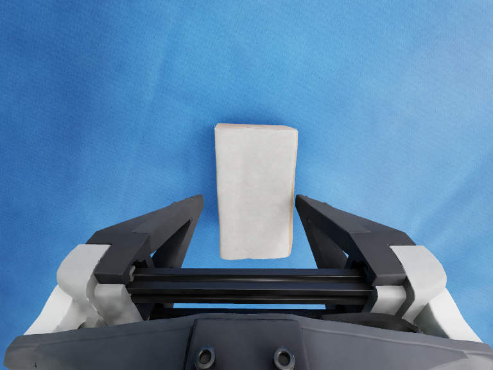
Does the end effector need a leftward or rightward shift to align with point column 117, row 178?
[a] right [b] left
b

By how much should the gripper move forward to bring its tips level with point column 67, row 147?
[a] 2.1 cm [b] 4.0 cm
b

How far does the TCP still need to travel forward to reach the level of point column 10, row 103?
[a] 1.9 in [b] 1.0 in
a

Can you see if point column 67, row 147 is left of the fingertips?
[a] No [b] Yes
b

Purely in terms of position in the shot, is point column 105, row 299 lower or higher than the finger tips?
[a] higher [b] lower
b

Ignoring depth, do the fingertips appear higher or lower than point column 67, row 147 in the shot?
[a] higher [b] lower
b

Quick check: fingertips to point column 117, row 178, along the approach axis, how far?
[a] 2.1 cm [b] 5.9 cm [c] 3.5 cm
c

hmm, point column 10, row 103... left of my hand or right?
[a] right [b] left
b

